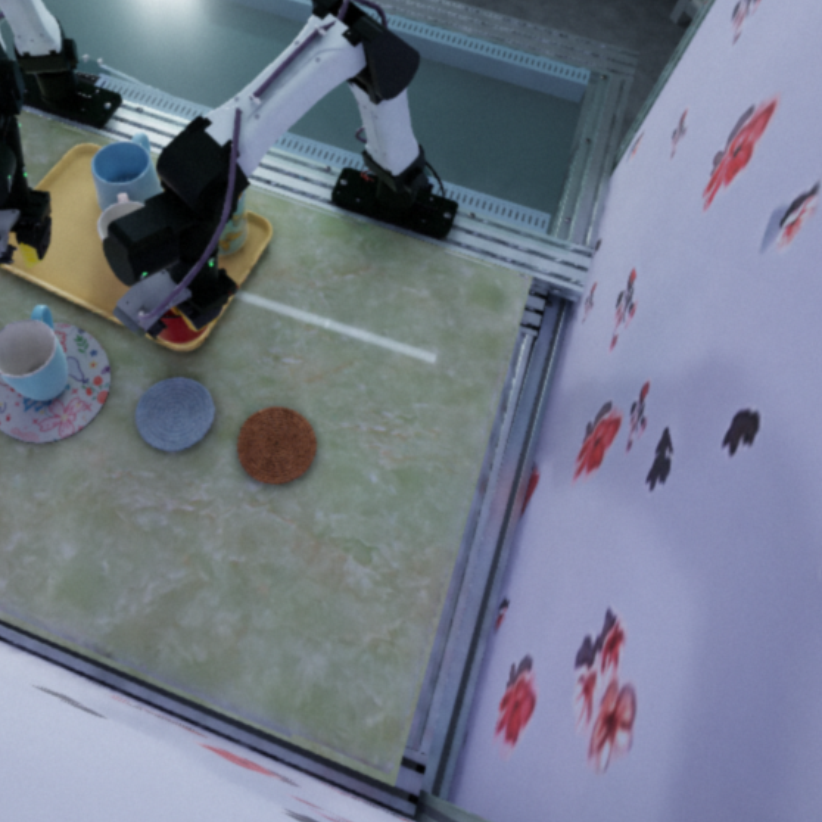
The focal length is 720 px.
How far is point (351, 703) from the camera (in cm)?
82.7
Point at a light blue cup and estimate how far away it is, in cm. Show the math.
Location: (22, 357)
Edge pixels: (15, 321), (41, 400)
Apparent size = √((41 − 15)² + (400 − 321)²) = 83 px
True size ≈ 11.0 cm
Distance = focal length × true size / apparent size = 720 × 11.0 / 83 = 95.4 cm
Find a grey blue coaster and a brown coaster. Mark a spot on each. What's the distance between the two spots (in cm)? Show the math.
Grey blue coaster: pixel (171, 411), depth ≈ 98.5 cm
Brown coaster: pixel (273, 442), depth ≈ 97.0 cm
Offset across the image ≈ 14.5 cm
Depth offset = 98.5 − 97.0 = 1.5 cm
Straight-line distance = √(offset across the image² + depth offset²) = √(14.5² + 1.5²) = 14.6 cm
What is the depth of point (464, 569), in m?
0.936
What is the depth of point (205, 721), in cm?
82.8
